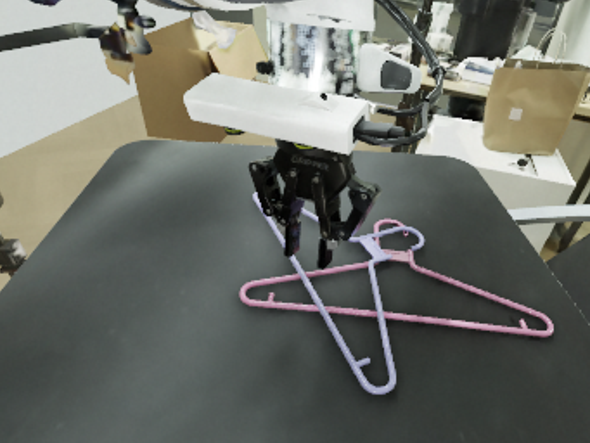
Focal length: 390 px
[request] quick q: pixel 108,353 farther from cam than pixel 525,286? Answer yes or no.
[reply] No
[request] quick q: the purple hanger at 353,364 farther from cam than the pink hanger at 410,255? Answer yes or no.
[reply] No
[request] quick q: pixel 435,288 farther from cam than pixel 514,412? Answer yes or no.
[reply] Yes
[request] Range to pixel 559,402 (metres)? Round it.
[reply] 0.36
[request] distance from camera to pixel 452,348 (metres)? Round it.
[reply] 0.42
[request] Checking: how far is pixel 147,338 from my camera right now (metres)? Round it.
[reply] 0.43
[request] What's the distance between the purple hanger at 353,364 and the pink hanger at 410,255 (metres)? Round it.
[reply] 0.20
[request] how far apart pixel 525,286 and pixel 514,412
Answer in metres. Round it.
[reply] 0.20
